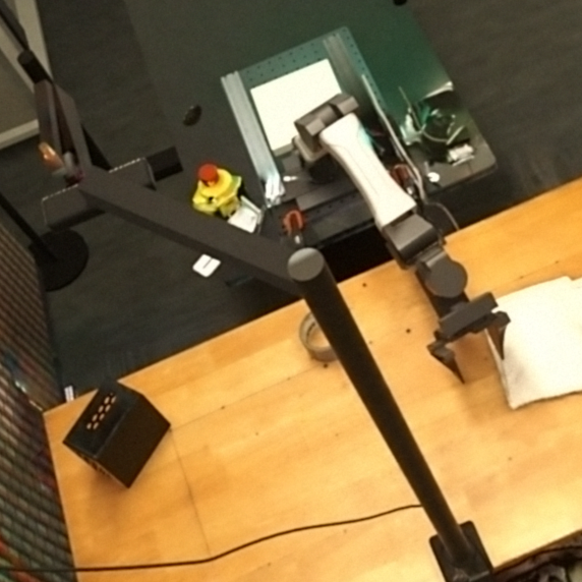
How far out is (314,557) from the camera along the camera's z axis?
174.8cm

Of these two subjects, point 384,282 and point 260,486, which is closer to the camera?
point 260,486

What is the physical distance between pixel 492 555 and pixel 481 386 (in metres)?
0.290

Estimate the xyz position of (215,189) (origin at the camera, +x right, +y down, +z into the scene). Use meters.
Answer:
(-0.148, -0.200, 2.159)

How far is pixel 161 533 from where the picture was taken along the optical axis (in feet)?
6.060

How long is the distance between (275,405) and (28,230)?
154.0 centimetres

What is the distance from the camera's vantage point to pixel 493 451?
68.92 inches

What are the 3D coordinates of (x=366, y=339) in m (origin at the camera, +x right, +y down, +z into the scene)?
(0.135, 0.086, 1.923)

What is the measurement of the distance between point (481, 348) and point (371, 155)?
402mm

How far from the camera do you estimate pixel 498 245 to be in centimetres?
194.4

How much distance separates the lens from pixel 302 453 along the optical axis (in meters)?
1.847

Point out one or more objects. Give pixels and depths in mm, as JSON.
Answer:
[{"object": "emergency stop button", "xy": [212, 195], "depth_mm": 2158}]

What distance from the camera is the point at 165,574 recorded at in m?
1.808

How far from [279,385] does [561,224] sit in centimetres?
58.3

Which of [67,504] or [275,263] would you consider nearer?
[275,263]

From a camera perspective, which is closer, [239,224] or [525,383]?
[525,383]

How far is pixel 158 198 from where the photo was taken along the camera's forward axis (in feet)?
3.584

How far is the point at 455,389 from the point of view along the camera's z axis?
1.826 meters
